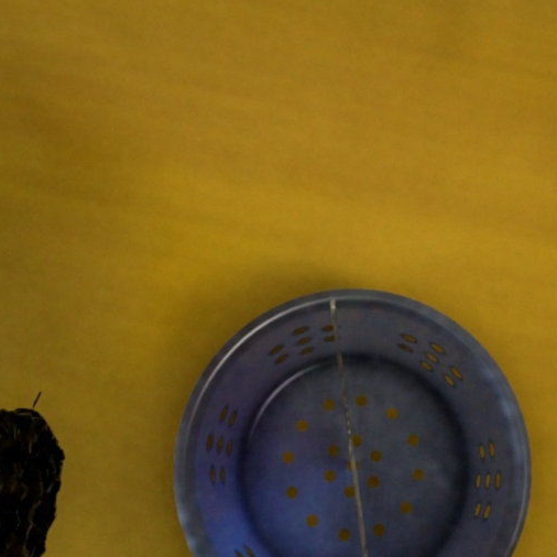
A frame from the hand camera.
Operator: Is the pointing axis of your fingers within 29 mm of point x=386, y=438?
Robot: No.
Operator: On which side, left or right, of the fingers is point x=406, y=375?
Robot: right
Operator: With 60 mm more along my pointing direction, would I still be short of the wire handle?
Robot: No.
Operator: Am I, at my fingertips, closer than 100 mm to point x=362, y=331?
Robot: Yes.
